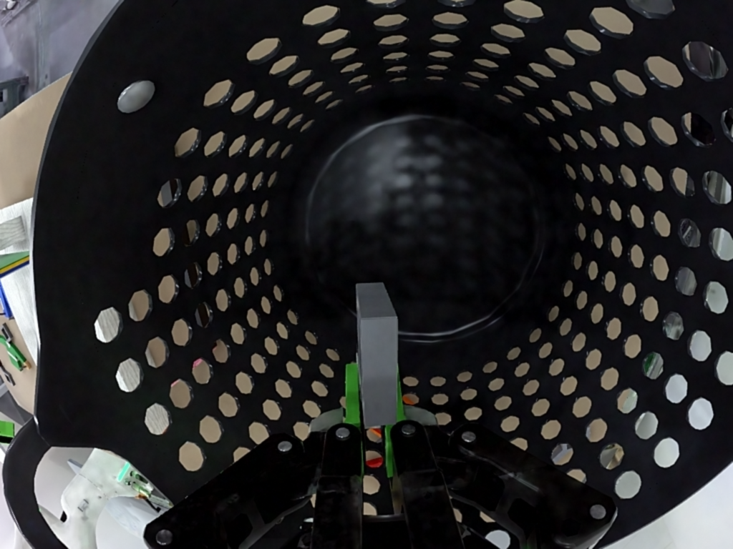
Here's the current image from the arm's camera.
### Give the depth of the black plastic basket at 491,260 relative to the camera.
approx. 254 millimetres

### From the camera, how far is point 692,238?
approx. 999 millimetres

### dist point 469,135 to the black plastic basket at 491,260?
approx. 93 millimetres

### i need the depth for point 106,194
approx. 90 millimetres

### What's the camera depth reading for point 469,135?
approx. 222 millimetres

### How far is point 396,104 from me, looking through this camera?
approx. 218 millimetres

### i need the depth for point 212,269
approx. 295 millimetres

